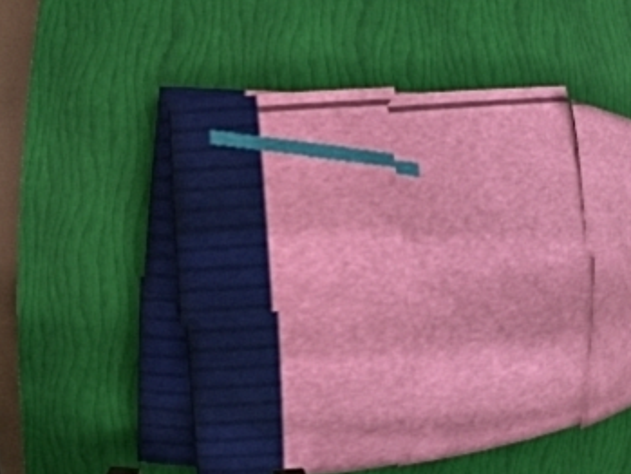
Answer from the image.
Q1. What's the distance from my viewpoint to the jogging trousers at (371, 344)? Tell me briefly.
A1. About 17.5 cm.

Q2. how far apart the surface at (212, 151) and the jogging trousers at (371, 344)
Tell me briefly.
A2. About 8.9 cm, straight-line.

Q3. please estimate depth for the surface at (597, 281)
Tell me briefly.
A3. Somewhere near 18.5 cm.

Q4. distance camera the surface at (565, 17)
Tell me briefly.
A4. About 20.8 cm.

Q5. At what distance from the camera does the surface at (212, 151) appear? Tell me briefly.
A5. Approximately 16.6 cm.

Q6. How far is the surface at (94, 460) from me, looking through this camera? Tell me briefly.
A6. It's about 17.7 cm away.

Q7. What depth would a depth sensor at the camera report for the surface at (73, 189)? Tell me briefly.
A7. It's about 17.4 cm away.

